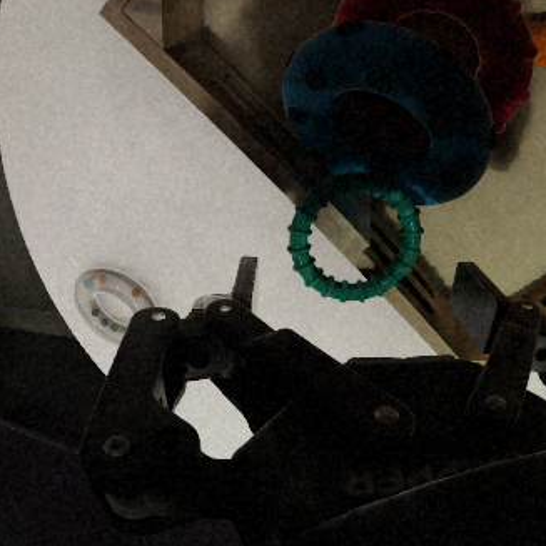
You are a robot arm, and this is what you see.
distance camera to the green ring at [303, 222] = 0.175 m
distance camera to the clear ring at [102, 329] = 0.337 m
distance camera to the blue ring at [433, 96] = 0.121 m
distance camera to the spot at pixel [202, 261] = 0.288 m
distance camera to the red ring at [505, 42] = 0.123 m
